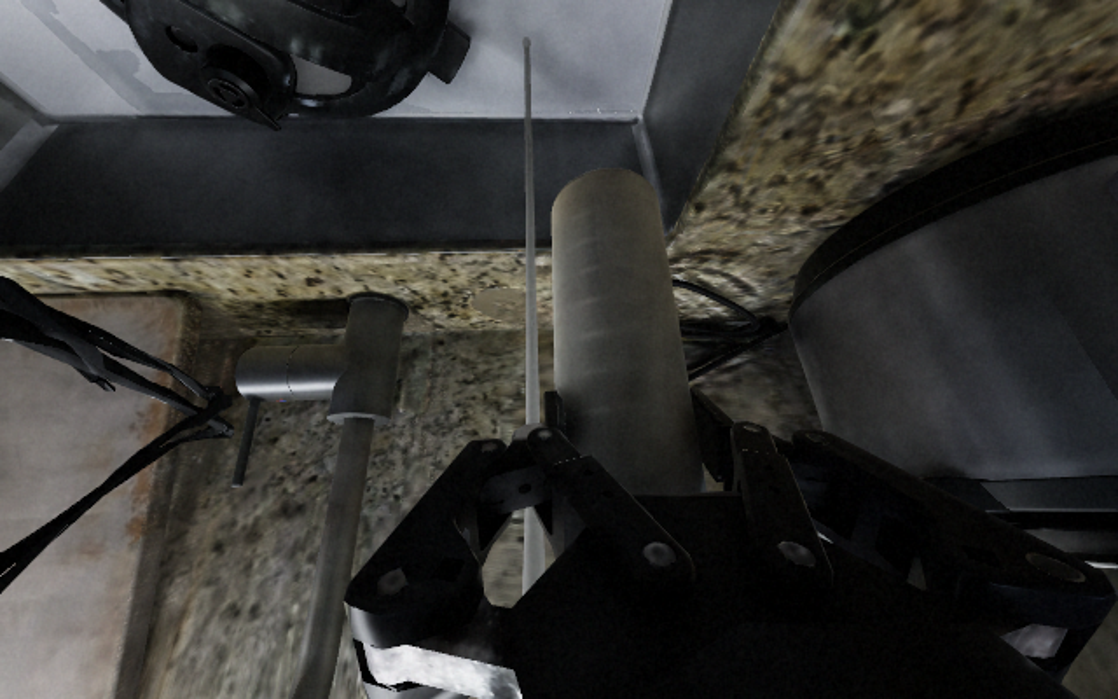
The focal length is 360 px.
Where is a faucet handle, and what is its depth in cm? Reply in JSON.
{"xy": [257, 376], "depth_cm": 28.3}
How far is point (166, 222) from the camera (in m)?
0.267
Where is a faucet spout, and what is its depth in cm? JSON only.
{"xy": [334, 574], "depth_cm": 24.0}
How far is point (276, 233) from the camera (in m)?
0.267
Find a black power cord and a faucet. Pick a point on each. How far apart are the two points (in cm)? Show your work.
Black power cord: at (764, 327), depth ≈ 37.6 cm
Faucet: at (360, 385), depth ≈ 28.1 cm
Difference across the image ≈ 37.1 cm
Depth difference = 37.6 − 28.1 = 9.5 cm
Distance = √(difference across the image² + depth difference²) = √(37.1² + 9.5²) = 38.3 cm
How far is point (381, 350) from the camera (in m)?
0.300
